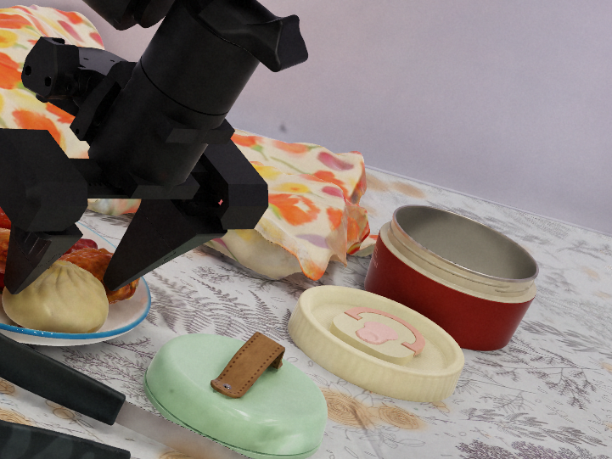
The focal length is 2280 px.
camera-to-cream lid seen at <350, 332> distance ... 1.5 m
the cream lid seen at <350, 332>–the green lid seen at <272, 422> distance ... 0.2 m
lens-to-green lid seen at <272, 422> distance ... 1.3 m
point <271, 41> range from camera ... 1.2 m
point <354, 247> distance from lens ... 1.7 m
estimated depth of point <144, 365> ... 1.4 m
